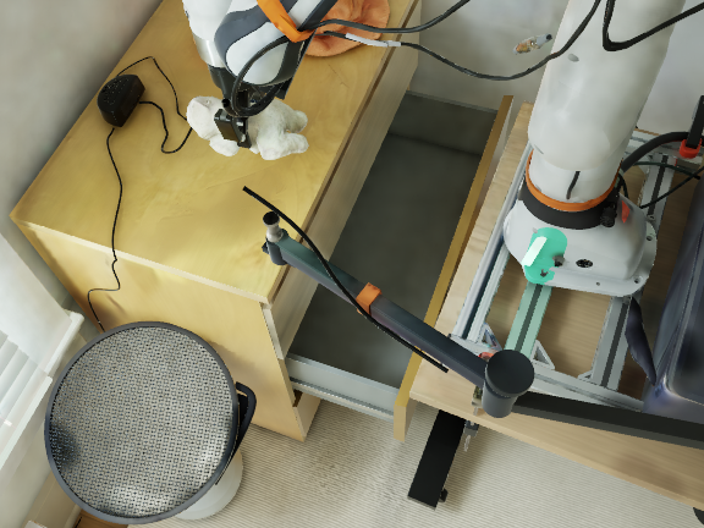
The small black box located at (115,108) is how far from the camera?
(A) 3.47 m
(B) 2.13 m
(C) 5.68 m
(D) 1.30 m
D
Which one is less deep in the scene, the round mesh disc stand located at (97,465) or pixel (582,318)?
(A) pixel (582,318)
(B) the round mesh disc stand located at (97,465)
A
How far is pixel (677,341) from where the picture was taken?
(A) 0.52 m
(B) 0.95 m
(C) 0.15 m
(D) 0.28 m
B
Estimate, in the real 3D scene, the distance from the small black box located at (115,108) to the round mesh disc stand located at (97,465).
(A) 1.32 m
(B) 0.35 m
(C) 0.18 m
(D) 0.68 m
D
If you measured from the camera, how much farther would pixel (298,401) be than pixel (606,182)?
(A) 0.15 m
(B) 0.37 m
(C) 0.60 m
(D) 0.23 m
C
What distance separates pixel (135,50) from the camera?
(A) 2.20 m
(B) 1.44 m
B
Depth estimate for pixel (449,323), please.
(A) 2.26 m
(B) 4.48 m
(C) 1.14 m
C
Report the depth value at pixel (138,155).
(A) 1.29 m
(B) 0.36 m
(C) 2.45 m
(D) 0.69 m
A
